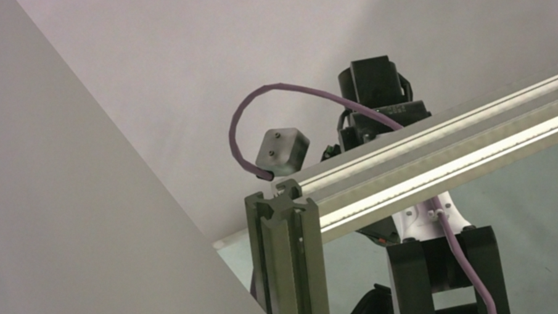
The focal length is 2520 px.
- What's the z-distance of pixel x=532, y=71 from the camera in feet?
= 9.7
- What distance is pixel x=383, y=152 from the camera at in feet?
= 4.4
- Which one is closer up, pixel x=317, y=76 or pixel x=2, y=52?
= pixel x=2, y=52
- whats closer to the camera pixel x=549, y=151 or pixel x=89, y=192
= pixel x=89, y=192
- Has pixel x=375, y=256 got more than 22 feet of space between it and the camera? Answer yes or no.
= no
